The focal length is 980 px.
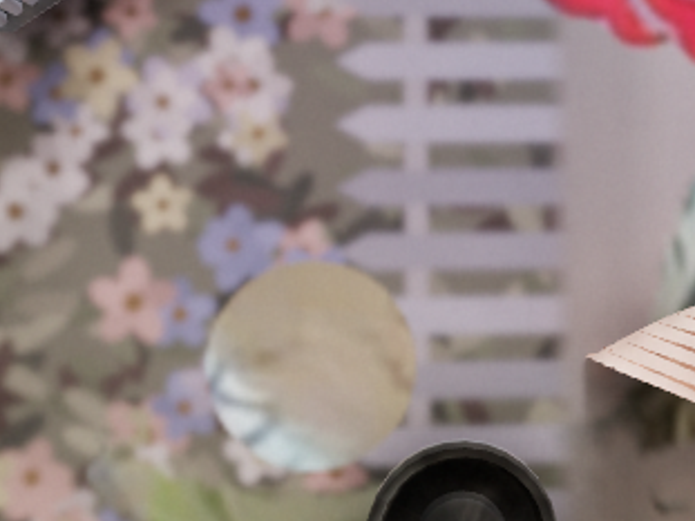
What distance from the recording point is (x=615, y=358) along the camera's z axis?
132mm

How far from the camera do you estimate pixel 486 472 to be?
0.441 ft

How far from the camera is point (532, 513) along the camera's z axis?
0.439 feet

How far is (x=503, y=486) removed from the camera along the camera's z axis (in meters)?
0.134
